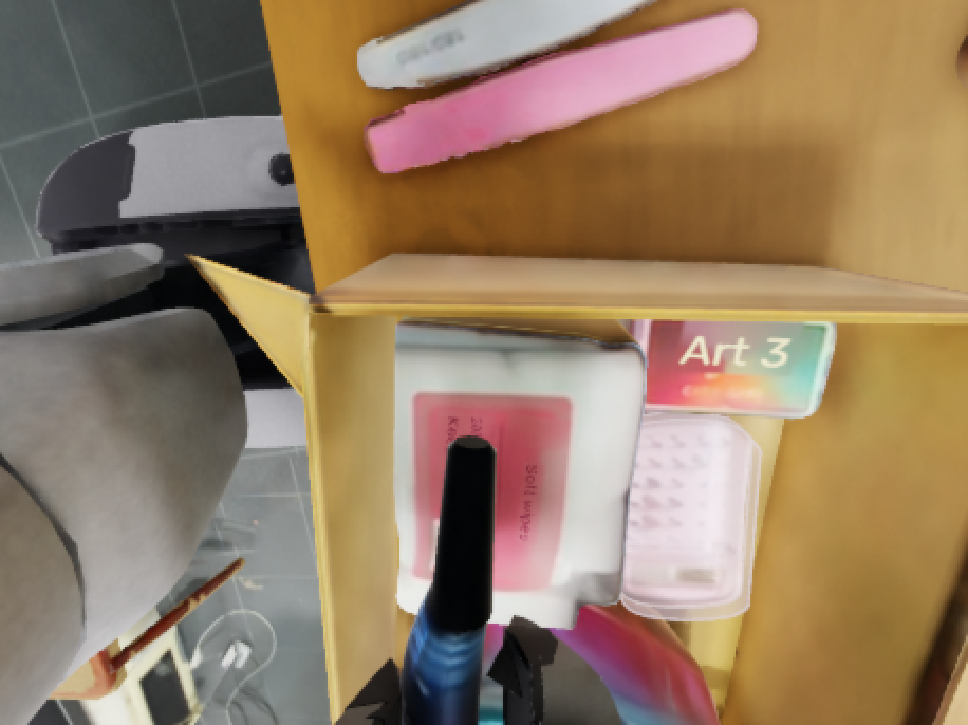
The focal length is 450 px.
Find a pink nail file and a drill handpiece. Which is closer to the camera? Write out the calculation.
Pink nail file: at (466, 113), depth ≈ 21.4 cm
Drill handpiece: at (449, 660), depth ≈ 11.6 cm
Depths: 11.6 < 21.4
Closer: drill handpiece
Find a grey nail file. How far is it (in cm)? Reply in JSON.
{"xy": [537, 15], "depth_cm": 20.0}
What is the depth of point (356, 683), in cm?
20.2
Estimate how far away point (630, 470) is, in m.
0.173
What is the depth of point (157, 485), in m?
0.248
